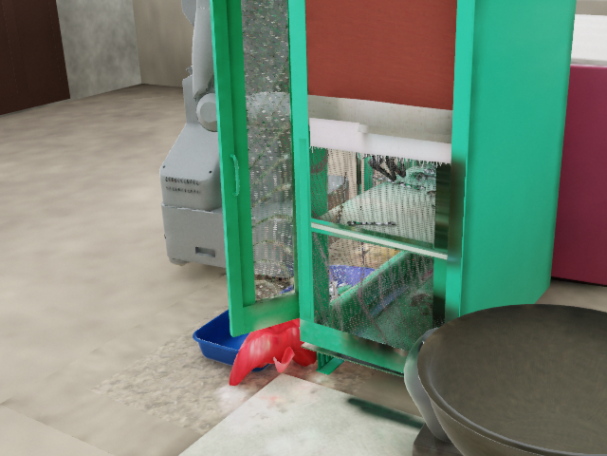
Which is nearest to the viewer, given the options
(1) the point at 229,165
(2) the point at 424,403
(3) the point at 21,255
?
(2) the point at 424,403

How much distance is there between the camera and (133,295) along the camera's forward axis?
252.7 cm

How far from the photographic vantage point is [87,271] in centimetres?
273.4

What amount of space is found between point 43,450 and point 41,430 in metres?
0.08

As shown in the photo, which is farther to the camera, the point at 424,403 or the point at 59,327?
the point at 59,327

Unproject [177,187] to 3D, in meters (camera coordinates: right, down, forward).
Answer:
(-0.406, -0.130, 2.519)

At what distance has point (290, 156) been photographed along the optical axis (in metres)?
1.84

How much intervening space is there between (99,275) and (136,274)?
12.9cm

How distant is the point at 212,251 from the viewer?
2552mm

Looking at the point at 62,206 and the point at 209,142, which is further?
the point at 62,206

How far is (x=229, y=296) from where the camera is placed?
1864 millimetres

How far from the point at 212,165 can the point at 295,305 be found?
28.14 inches

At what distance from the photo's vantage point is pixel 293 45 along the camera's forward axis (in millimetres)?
1715

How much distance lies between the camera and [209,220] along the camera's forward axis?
249.9 centimetres

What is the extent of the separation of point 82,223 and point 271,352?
152.8cm

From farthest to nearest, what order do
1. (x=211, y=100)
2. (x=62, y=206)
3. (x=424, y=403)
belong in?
1. (x=62, y=206)
2. (x=211, y=100)
3. (x=424, y=403)

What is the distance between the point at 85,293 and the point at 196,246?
0.40 m

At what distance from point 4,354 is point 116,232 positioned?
958mm

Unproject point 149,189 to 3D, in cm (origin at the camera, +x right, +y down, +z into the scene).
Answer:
(-71.2, -17.8, 360.2)

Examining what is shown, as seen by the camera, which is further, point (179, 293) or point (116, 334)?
point (179, 293)

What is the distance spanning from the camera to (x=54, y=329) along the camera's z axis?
2332 mm

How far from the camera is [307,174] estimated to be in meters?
1.80

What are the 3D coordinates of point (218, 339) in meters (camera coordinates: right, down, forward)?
(-0.239, 0.314, 2.196)
